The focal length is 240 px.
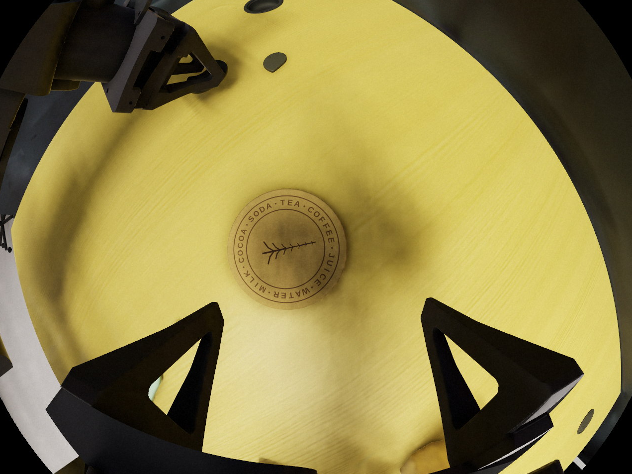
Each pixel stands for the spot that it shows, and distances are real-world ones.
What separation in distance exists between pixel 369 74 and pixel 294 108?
0.088 m

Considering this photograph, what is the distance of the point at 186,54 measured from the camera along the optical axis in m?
0.116

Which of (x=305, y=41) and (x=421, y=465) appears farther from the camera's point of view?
(x=305, y=41)

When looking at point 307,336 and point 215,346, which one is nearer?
point 215,346

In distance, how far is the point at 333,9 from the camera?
0.219m

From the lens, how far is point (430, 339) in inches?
3.78

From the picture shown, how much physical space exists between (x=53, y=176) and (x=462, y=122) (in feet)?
1.875

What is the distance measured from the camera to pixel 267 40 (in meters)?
0.216

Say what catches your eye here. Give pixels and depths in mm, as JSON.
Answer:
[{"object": "round coaster", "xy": [309, 250], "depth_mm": 188}]

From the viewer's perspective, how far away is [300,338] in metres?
0.188

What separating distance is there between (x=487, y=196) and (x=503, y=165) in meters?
0.047

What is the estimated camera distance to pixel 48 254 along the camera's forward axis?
207 mm

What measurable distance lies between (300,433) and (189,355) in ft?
0.421

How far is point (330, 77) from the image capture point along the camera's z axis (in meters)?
0.208

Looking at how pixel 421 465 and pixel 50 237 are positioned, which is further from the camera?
pixel 50 237

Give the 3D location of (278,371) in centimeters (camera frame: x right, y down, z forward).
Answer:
(-3.2, 11.6, 18.5)

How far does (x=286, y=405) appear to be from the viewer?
0.182m

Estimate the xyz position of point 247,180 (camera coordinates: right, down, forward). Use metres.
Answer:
(-0.059, -0.049, 0.201)
